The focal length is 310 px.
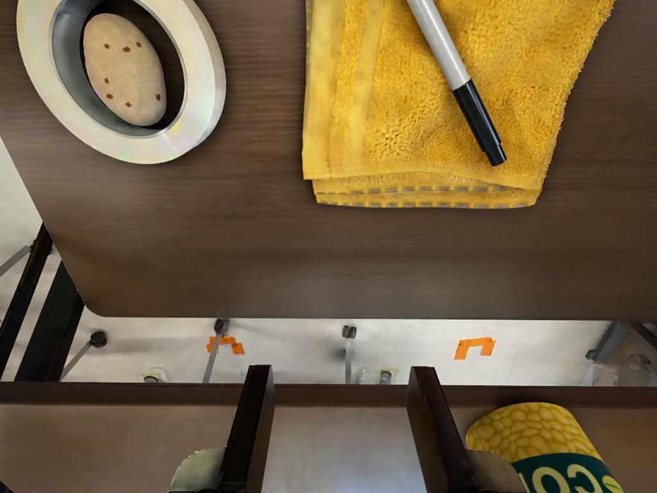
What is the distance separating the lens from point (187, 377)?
147.5cm

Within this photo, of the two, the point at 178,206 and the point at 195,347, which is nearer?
the point at 178,206

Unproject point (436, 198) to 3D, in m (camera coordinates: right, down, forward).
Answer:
(0.085, -0.038, 0.246)

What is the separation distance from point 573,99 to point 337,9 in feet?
0.566

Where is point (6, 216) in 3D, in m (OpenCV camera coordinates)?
(-1.086, -0.103, 1.059)

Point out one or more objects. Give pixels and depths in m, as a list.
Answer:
- marker (455,73): 0.176 m
- white masking tape roll (192,37): 0.180 m
- plush potato (127,54): 0.180 m

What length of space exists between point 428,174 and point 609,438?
205mm

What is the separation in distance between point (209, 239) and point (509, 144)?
0.244 metres

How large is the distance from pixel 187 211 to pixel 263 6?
158 mm

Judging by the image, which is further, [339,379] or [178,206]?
[339,379]

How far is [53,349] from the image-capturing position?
0.938 feet

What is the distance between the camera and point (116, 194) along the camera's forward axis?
25.5 cm

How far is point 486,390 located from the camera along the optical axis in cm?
19.2

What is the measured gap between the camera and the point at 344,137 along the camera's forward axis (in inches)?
8.45

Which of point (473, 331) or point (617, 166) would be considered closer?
point (617, 166)

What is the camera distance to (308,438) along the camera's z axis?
0.657 ft

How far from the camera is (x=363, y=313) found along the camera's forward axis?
0.318m

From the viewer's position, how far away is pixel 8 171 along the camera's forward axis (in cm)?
97.9
